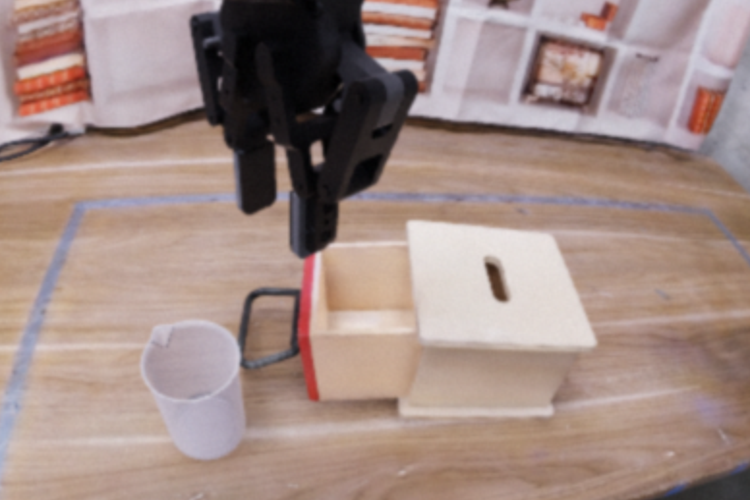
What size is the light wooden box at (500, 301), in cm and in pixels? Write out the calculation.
Real span ≈ 18.1 cm
Opposite edges: (494, 420), (504, 230)
Span in the image = √((504 - 494)² + (420 - 230)²) = 190 px
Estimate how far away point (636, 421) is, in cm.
52.3
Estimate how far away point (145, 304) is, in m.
0.49
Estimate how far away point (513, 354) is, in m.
0.43
